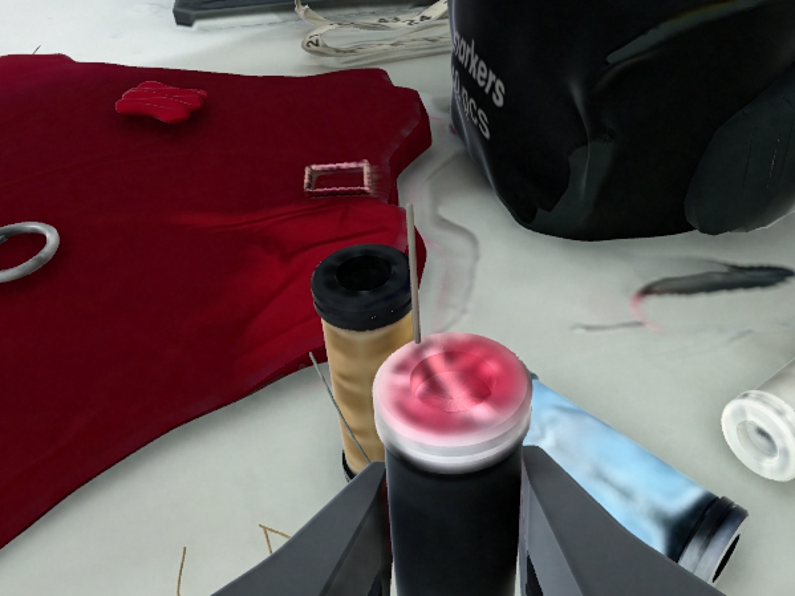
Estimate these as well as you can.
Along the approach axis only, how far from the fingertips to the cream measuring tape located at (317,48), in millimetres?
278 millimetres.
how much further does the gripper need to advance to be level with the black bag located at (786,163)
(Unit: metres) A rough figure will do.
0.11 metres.
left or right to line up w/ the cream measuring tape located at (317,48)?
Left.
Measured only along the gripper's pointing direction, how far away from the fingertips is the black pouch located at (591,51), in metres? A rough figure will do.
0.10 metres.
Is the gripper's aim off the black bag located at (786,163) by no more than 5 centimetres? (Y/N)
N.
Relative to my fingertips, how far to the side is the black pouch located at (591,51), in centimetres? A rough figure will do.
3 centimetres right.
